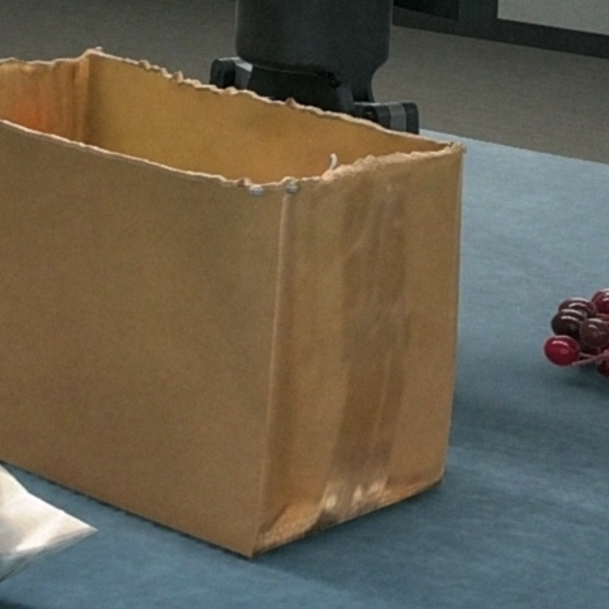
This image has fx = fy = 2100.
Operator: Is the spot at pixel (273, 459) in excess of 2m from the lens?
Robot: no
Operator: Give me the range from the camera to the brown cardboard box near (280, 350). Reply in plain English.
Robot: Depth: 0.819m.
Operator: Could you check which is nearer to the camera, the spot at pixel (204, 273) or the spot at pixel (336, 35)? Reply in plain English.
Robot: Pretty sure it's the spot at pixel (204, 273).
